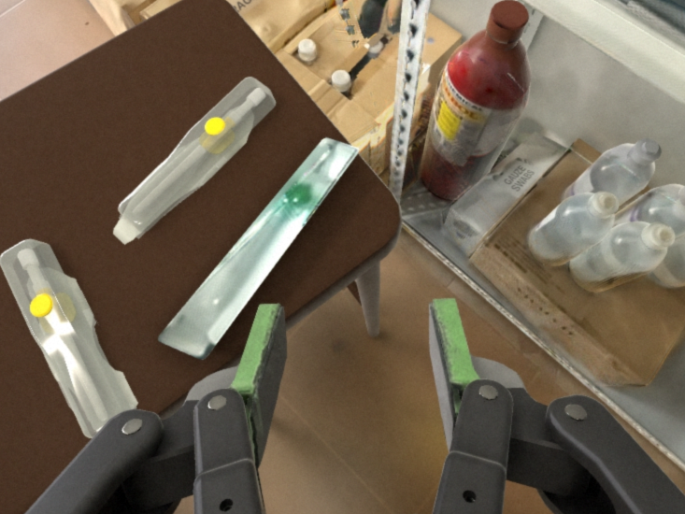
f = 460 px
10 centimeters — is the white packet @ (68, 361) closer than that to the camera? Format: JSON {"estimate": false}
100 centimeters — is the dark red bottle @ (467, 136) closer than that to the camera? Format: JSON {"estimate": true}
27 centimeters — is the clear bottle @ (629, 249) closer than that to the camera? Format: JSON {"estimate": false}
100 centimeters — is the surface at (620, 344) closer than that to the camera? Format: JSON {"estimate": true}
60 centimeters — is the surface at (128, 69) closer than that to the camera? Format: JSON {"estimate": true}
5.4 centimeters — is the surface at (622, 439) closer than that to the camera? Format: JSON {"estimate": false}
